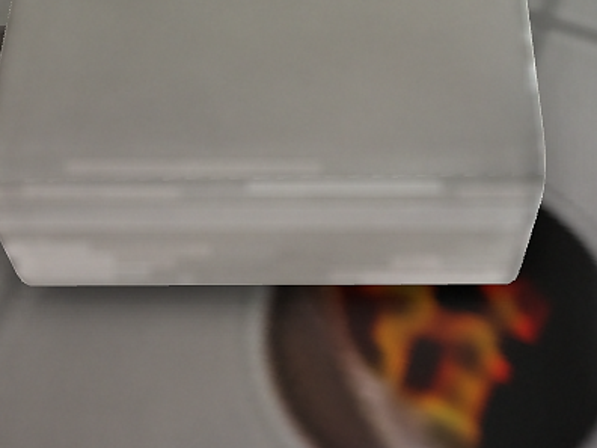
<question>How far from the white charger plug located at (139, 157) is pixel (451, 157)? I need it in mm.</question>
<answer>31 millimetres.</answer>
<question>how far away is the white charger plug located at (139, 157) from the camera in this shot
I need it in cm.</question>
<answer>11.4 centimetres.</answer>
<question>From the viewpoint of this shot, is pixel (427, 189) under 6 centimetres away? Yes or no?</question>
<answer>No.</answer>
